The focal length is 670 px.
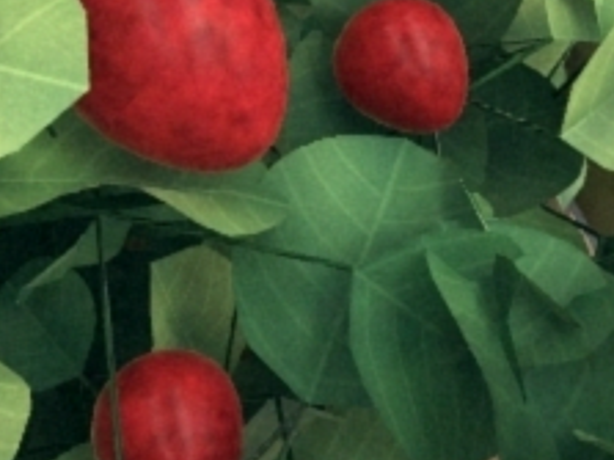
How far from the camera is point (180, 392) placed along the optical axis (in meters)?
0.113

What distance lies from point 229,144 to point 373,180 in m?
0.036

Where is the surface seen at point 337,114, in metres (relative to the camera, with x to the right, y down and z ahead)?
(0.006, -0.025, 0.140)

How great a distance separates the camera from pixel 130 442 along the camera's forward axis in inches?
4.35

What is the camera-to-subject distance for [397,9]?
126mm

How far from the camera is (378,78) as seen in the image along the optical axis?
5.00 inches

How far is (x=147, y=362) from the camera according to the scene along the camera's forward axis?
11.8 cm

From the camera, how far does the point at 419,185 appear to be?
0.128m

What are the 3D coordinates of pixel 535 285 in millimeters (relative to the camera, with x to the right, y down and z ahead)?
(36, 8, 117)

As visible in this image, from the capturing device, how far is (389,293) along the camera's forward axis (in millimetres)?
117

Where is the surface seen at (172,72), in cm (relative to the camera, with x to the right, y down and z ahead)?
(-2.0, -2.3, 9.3)

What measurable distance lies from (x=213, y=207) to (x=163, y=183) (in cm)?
1.4

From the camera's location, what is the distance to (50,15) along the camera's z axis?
84mm

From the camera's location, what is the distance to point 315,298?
12.3 centimetres
